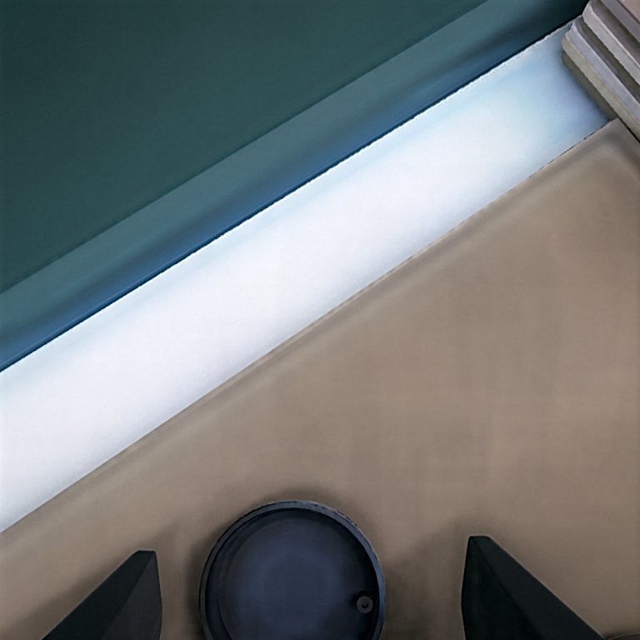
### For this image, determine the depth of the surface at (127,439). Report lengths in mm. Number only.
134

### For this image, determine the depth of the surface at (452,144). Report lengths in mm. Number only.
143

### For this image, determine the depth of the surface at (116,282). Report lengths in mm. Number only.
147

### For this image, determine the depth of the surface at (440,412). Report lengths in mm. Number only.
128

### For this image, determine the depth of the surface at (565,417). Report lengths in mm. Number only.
127

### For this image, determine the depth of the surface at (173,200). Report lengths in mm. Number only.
150

